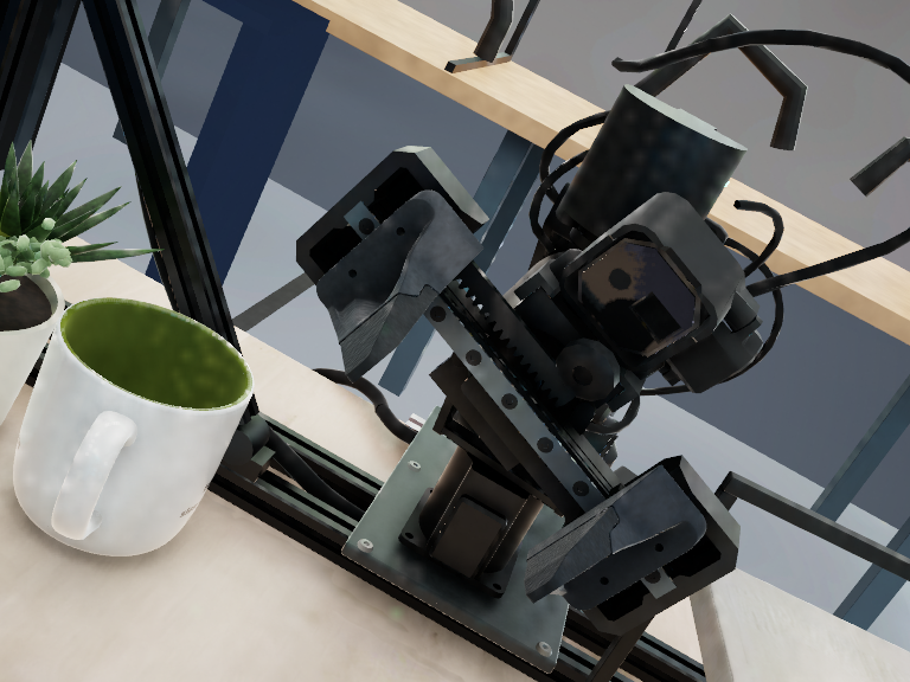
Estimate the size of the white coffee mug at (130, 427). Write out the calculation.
Physical size ≈ 12.8 cm
Opposite edges: (87, 551), (171, 310)
Apparent size = √((171 − 87)² + (551 − 310)²) = 255 px
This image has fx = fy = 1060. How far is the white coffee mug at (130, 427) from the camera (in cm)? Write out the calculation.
Distance = focal length × physical size / apparent size = 1060 × 12.8 / 255 = 53.2 cm
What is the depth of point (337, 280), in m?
0.376
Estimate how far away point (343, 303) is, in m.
0.377
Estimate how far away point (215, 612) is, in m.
0.515
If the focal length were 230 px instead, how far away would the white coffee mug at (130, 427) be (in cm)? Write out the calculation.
Distance = focal length × physical size / apparent size = 230 × 12.8 / 255 = 11.5 cm
